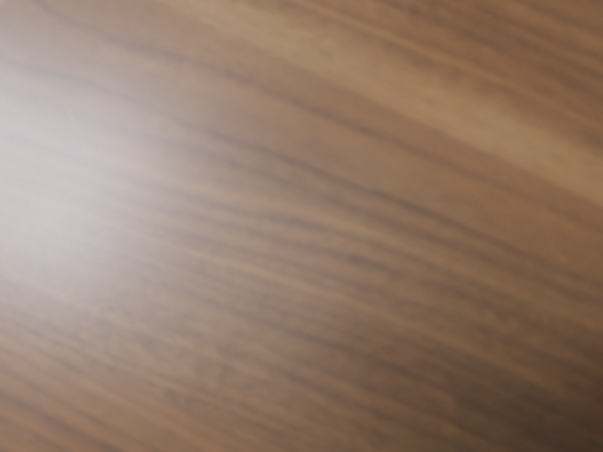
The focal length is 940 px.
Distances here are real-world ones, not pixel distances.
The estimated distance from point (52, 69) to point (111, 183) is 3.7 cm.
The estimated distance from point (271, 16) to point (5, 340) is 12.3 cm.
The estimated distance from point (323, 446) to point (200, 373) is 4.2 cm.
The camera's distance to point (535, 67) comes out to 27.3 cm.
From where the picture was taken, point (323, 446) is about 27.9 cm away.
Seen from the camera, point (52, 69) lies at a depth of 27.3 cm.
